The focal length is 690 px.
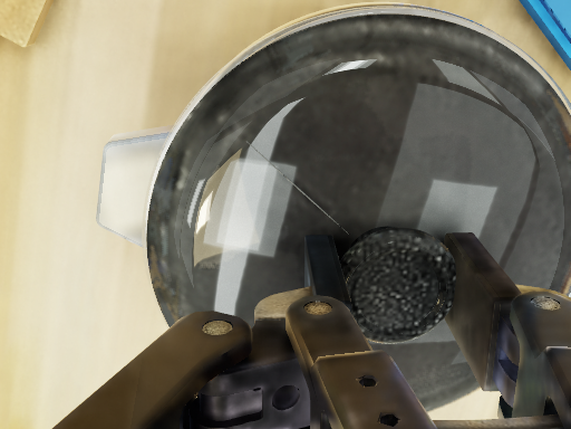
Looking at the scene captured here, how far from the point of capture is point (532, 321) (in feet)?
0.397

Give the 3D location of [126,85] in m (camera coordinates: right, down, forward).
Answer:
(-0.055, -0.045, 0.238)

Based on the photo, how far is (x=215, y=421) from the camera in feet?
0.398

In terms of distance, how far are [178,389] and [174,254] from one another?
0.237 feet

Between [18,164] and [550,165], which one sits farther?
[18,164]

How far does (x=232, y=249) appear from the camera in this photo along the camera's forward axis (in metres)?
0.170

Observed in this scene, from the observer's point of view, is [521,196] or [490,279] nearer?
[490,279]

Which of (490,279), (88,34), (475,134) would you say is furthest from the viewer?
(88,34)

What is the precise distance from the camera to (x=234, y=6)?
9.05 inches

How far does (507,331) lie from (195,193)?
7.8cm

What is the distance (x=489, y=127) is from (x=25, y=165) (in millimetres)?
164

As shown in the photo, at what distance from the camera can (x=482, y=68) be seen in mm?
161

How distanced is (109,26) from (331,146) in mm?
109

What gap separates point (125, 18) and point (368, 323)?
13.5cm

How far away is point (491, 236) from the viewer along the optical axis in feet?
0.573

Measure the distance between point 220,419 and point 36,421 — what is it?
0.636ft

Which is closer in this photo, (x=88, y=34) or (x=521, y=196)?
(x=521, y=196)

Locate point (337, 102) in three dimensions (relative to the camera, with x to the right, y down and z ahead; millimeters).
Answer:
(12, -26, 159)

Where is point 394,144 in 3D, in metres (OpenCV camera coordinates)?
(0.026, -0.017, 0.163)

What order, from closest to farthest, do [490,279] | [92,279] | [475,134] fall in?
[490,279]
[475,134]
[92,279]

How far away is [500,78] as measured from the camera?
6.40 inches

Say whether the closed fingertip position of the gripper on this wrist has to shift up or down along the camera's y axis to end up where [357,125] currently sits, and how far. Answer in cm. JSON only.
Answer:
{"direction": "up", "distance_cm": 3.5}

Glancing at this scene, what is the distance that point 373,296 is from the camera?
0.527 ft

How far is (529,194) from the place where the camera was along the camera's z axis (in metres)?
0.172

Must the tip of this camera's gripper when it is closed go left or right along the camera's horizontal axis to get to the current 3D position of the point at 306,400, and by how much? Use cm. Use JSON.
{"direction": "left", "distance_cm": 2.2}

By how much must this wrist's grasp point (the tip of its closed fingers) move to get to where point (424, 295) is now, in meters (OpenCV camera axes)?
(0.007, 0.005, -0.011)

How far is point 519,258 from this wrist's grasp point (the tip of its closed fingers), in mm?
36
